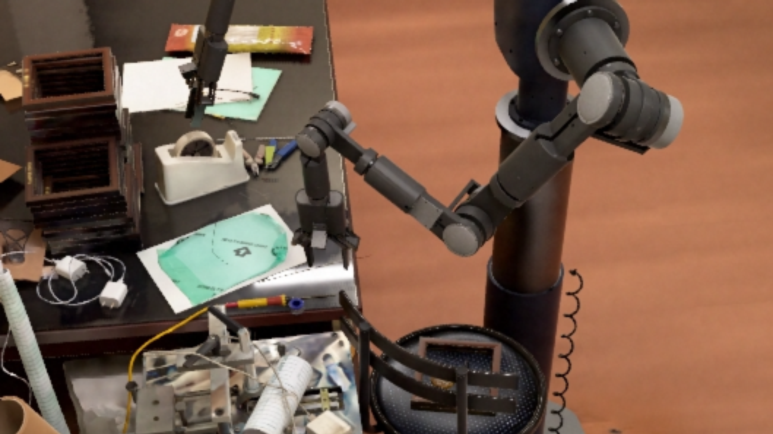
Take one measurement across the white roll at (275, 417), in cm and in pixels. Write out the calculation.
Physical span ≈ 6.7 cm
Edges: (255, 407), (289, 424)
Span in pixels = √((289 - 255)² + (424 - 407)²) = 38 px
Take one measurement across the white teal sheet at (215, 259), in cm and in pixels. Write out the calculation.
Physical span ≈ 30.6 cm
Edges: (156, 283), (290, 230)
Span in pixels = √((290 - 156)² + (283 - 230)²) = 144 px
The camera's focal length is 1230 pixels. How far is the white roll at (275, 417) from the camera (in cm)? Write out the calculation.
Distance from the camera = focal length · physical span / span in pixels = 1230 · 6.7 / 38 = 216.9 cm
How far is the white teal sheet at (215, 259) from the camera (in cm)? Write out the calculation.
Distance from the camera = focal length · physical span / span in pixels = 1230 · 30.6 / 144 = 261.4 cm
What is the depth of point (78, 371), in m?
2.609
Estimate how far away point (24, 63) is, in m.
2.592
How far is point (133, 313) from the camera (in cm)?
246.1
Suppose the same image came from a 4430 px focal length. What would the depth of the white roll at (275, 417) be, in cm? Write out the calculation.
Distance from the camera = focal length · physical span / span in pixels = 4430 · 6.7 / 38 = 781.1 cm
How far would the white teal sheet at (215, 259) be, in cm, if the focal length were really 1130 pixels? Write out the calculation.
Distance from the camera = focal length · physical span / span in pixels = 1130 · 30.6 / 144 = 240.1 cm
